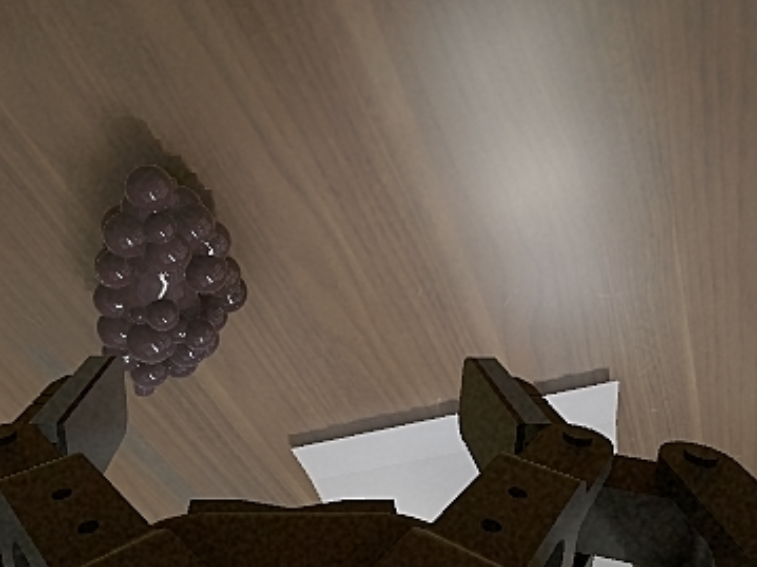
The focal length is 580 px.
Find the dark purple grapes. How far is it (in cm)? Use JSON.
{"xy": [142, 317], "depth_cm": 28.4}
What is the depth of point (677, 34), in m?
0.258
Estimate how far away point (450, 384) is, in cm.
38.3
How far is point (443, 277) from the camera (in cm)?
33.4
